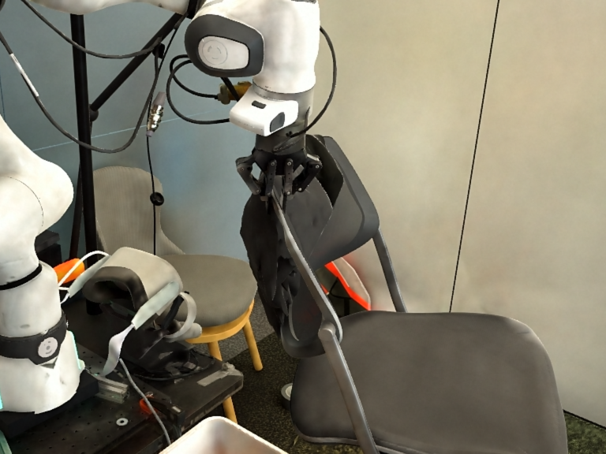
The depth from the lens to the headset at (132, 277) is 4 ft.
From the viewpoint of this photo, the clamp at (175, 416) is 4 ft away.
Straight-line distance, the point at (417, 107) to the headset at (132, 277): 5 ft.
